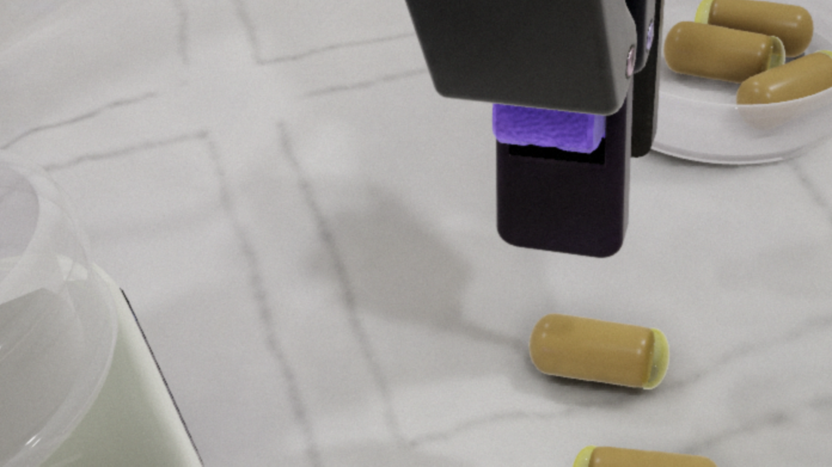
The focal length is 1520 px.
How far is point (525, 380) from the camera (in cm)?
30.6
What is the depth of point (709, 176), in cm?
33.1
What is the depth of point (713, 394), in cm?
29.6
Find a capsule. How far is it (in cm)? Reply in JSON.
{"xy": [623, 357], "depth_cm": 29.4}
